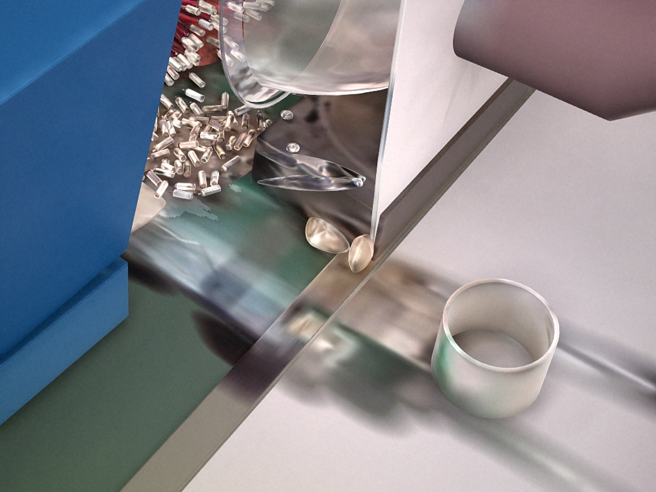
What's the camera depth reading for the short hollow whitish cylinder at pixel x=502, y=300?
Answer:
Approx. 90.5 centimeters.
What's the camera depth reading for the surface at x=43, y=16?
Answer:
Approx. 63.8 centimeters.
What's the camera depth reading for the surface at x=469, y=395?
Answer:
Approx. 87.3 centimeters.
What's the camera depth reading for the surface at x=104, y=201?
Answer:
Approx. 78.0 centimeters.
